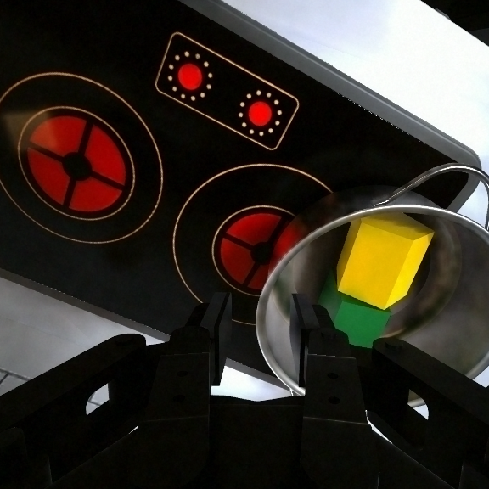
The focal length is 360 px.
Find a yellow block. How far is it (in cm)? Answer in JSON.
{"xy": [386, 258], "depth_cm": 16.9}
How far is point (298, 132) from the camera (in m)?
0.183
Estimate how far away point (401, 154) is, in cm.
18.7
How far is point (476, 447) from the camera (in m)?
0.078
